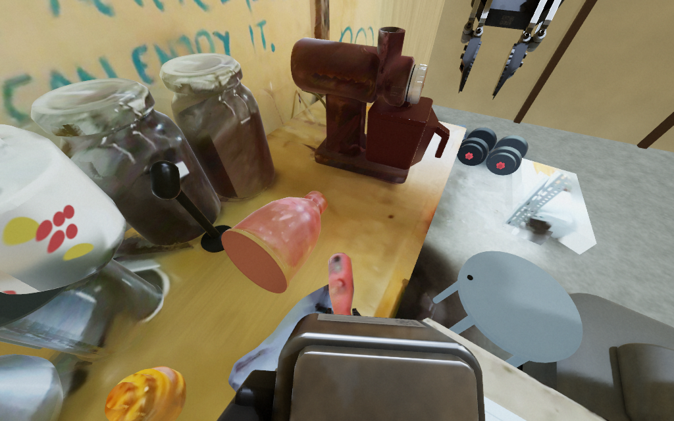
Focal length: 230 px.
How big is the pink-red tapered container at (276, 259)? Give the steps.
Real span ≈ 13.2 cm
Opposite edges: (244, 275), (299, 198)
Span in pixels = √((299 − 244)² + (275 − 198)²) = 95 px
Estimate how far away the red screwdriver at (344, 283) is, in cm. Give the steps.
Real span ≈ 2.1 cm
Opposite edges: (328, 284), (354, 283)
Span in pixels = √((354 − 328)² + (284 − 283)²) = 26 px
Depth = focal length × real span ÷ span in pixels = 230 × 2.1 ÷ 26 = 18.6 cm
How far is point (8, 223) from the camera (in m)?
0.147
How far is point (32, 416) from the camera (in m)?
0.205
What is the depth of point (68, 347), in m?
0.227
